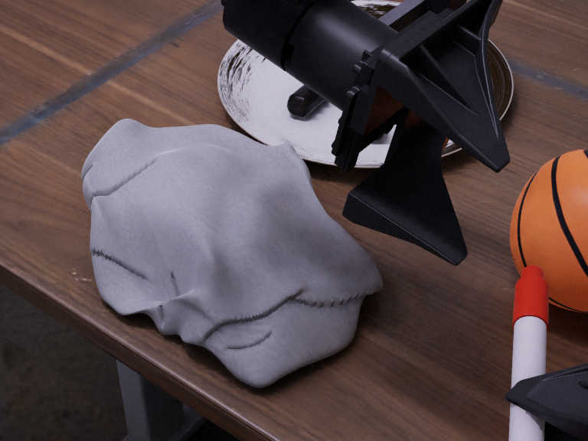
Question: Can you tell me whether the point at (587, 33) or the point at (275, 345) is closer to the camera?
(1) the point at (275, 345)
(2) the point at (587, 33)
Answer: 1

Question: What is the distance between the camera and the light grey cloth at (242, 278)?
(1) 127 cm
(2) 77 cm
Answer: 2

Question: Distance from the point at (337, 135) to the light grey cloth at (242, 278)?
(1) 16 cm
(2) 41 cm
(3) 25 cm
Answer: 1

Question: Does the camera see the point at (246, 314) from a shorter distance than the point at (335, 141)?
(1) No
(2) Yes
Answer: 1

